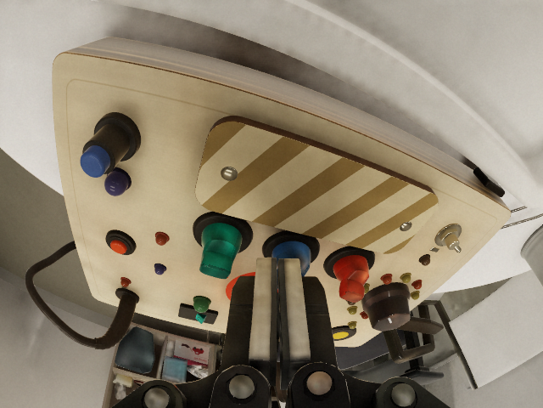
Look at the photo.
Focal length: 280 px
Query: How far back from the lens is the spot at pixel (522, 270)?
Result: 187 mm
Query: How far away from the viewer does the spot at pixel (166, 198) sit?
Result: 91 mm
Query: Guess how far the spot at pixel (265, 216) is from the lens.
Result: 91 mm
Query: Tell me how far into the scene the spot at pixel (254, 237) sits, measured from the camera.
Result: 104 mm
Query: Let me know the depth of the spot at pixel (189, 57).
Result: 79 mm
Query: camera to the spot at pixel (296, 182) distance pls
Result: 82 mm
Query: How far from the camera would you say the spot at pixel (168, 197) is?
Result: 91 mm
